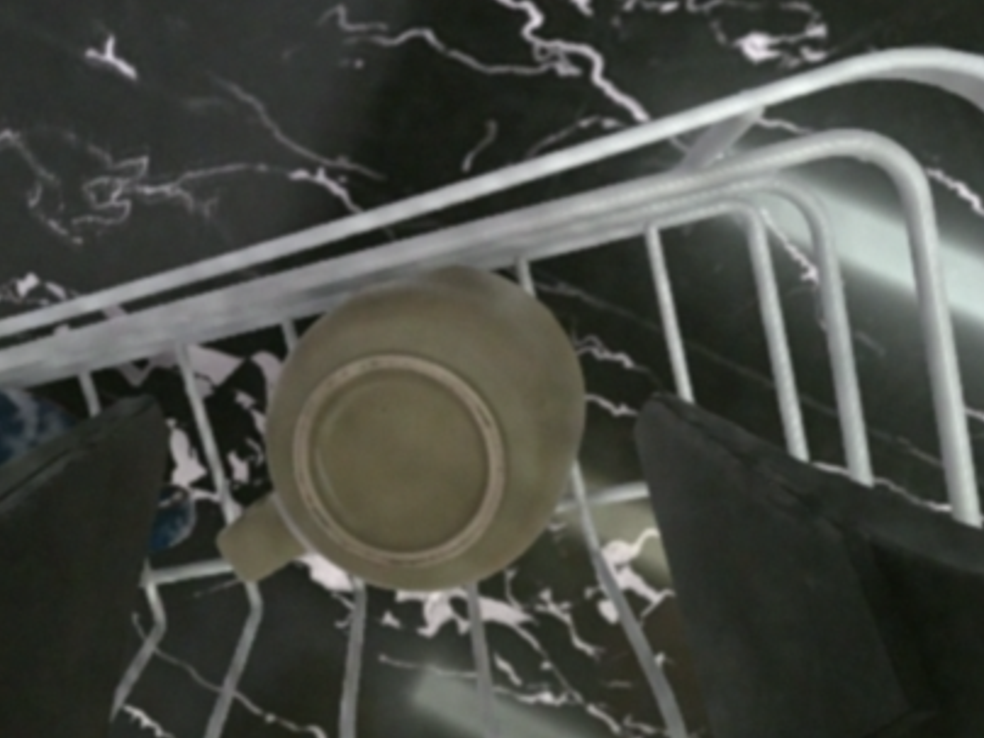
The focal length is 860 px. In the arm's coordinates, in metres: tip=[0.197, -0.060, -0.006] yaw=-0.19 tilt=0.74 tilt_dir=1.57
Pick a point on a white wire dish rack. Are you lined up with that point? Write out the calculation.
White wire dish rack: pixel (130, 339)
Spot straight below the gripper: (404, 379)
Gap right in the picture ≈ -0.066 m
Gap up in the picture ≈ 0.003 m
Picture right, in the arm's axes = (cos(yaw), sin(yaw)) = (cos(-0.19), sin(-0.19)) = (0.982, -0.189)
Picture up, in the arm's axes = (-sin(yaw), cos(yaw)) = (0.189, 0.982)
Move = gap right * picture right + gap up * picture up = -0.066 * (0.982, -0.189) + 0.003 * (0.189, 0.982) = (-0.064, 0.015) m
Goal = tip + move = (0.197, -0.060) + (-0.064, 0.015) = (0.133, -0.045) m
Length of the move = sqrt((-0.064)^2 + 0.015^2) = 0.066 m
Lined up (within 0.02 m)? 0.066 >= 0.02, so no
